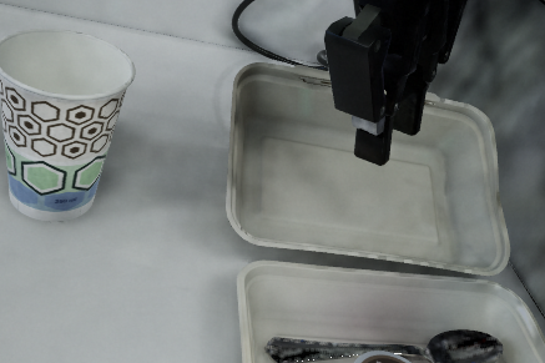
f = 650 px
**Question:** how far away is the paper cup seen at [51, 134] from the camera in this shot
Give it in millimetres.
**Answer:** around 411 mm

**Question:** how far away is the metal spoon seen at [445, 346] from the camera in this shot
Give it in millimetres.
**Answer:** around 467 mm

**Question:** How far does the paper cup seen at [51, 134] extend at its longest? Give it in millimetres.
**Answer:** around 133 mm

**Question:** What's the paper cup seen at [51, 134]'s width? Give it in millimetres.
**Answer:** around 73 mm

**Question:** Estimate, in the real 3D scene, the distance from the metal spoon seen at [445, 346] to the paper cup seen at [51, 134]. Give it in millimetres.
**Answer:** around 306 mm

